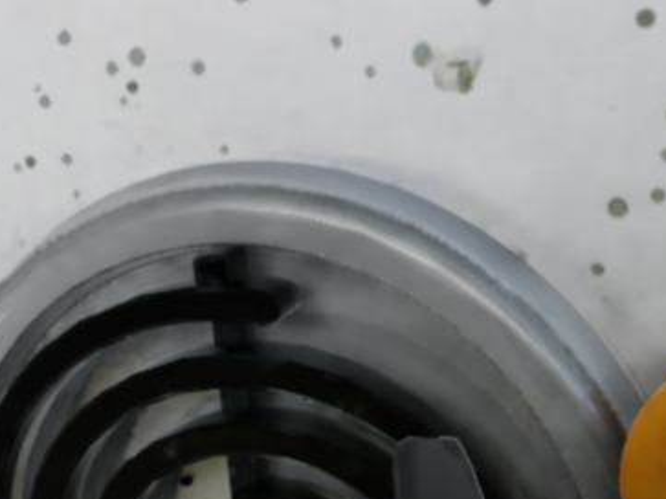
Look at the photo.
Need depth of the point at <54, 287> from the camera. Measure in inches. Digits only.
8.8
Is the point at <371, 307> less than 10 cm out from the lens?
Nope.
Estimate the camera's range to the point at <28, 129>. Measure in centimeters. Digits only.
23.3
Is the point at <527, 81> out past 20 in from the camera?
Nope.
